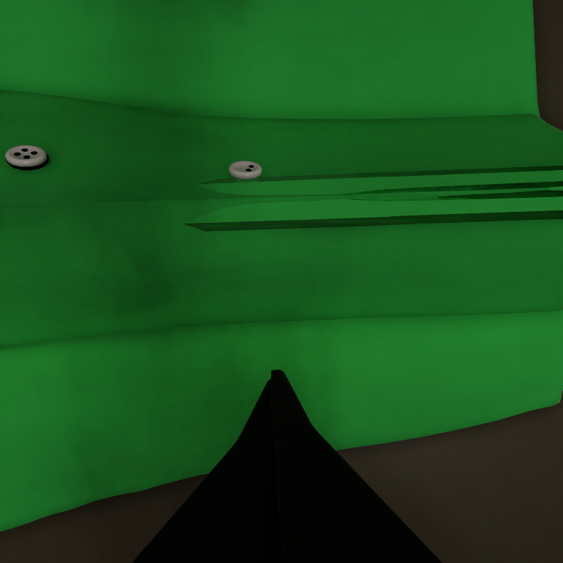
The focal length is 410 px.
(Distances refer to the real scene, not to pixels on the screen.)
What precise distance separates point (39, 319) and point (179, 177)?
0.278 ft

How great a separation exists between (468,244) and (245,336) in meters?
0.096

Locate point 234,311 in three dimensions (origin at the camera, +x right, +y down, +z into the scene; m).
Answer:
(-0.020, 0.012, 0.168)

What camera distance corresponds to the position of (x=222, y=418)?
17.9 centimetres

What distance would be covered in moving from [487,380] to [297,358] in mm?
83

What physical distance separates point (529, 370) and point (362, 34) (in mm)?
162

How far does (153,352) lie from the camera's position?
0.581 ft

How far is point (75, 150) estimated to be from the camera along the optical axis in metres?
0.127

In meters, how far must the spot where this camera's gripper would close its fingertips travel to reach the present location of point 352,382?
0.071

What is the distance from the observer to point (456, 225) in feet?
0.420

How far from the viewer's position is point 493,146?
0.487 ft

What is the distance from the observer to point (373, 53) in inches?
6.90

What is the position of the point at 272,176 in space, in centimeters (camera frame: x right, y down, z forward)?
(-0.3, -3.3, 12.7)

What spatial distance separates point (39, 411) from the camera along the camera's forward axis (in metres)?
0.171

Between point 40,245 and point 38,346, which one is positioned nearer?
point 40,245

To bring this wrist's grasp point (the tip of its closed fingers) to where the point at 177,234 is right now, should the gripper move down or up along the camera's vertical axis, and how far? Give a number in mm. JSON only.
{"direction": "up", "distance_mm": 45}

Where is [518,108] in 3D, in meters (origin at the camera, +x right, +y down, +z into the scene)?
(0.102, -0.075, 0.176)

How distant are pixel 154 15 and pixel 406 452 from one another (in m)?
0.222

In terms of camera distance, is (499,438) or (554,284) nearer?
(554,284)

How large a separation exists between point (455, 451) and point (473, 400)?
29mm

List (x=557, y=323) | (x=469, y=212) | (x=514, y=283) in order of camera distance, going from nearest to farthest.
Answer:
(x=469, y=212) → (x=514, y=283) → (x=557, y=323)

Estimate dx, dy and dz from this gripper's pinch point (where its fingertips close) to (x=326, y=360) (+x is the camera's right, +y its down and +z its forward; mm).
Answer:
(21, 3, 62)

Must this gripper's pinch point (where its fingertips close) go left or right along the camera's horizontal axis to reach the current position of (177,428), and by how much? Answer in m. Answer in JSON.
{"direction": "left", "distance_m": 0.045}

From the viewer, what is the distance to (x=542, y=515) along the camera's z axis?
0.189 meters

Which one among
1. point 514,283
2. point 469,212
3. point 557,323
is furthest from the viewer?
point 557,323

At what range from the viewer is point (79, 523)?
19.1cm
